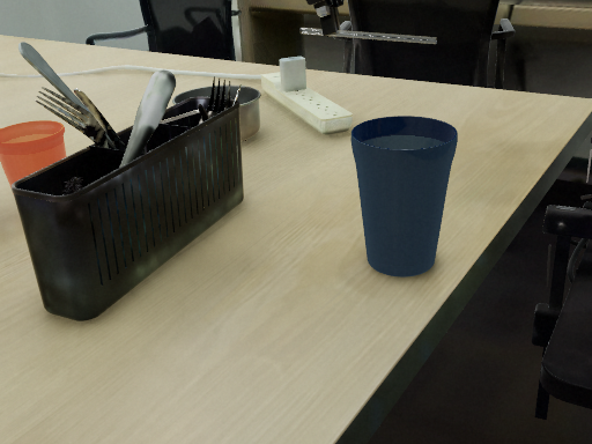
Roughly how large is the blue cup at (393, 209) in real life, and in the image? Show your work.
Actual size: about 13.8 cm
Edge pixels: (384, 273), (407, 115)
Size in pixels = sqrt((407 - 384)^2 + (273 - 115)^2) = 160 px
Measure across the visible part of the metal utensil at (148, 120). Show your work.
Actual size: about 2.0 cm
Edge pixels: (136, 115), (158, 124)
Size in pixels = sqrt((158 - 136)^2 + (124 - 115)^2) = 24 px
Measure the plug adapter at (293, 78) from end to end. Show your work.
Actual size: about 5.2 cm
Edge pixels: (293, 56), (293, 91)
Size in pixels = 91 - 56 = 35 px
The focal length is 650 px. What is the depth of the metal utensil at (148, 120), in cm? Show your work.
Distance = focal length * actual size / size in pixels = 650 * 2.0 / 24 = 54.2 cm
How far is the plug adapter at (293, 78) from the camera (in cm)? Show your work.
Distance = focal length * actual size / size in pixels = 650 * 5.2 / 35 = 96.6 cm
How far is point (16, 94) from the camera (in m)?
1.174
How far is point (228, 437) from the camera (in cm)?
40.1
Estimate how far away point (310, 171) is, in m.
0.783
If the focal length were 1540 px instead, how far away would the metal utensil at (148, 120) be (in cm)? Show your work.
Distance = focal length * actual size / size in pixels = 1540 * 2.0 / 24 = 128.3 cm
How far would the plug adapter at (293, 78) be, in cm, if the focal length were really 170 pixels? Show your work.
Distance = focal length * actual size / size in pixels = 170 * 5.2 / 35 = 25.3 cm
